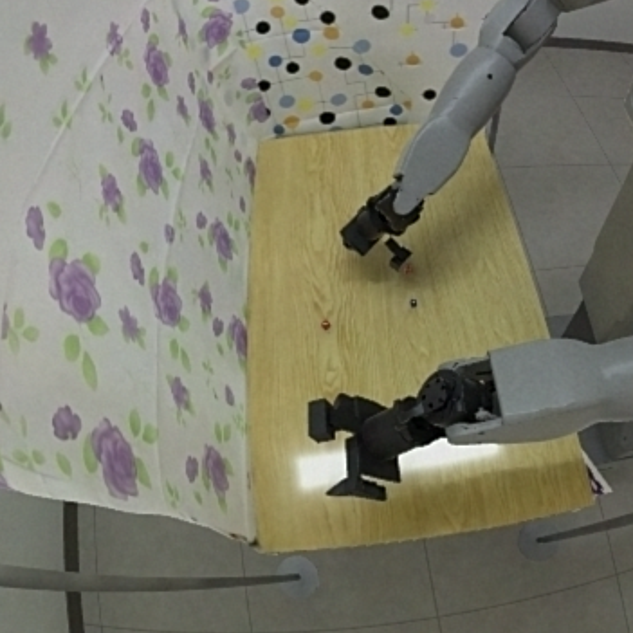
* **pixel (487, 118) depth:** 733 millimetres
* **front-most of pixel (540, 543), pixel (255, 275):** Pixel (255, 275)
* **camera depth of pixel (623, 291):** 703 millimetres
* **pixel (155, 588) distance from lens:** 601 millimetres
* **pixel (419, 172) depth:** 737 millimetres
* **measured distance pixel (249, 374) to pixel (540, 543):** 1060 millimetres
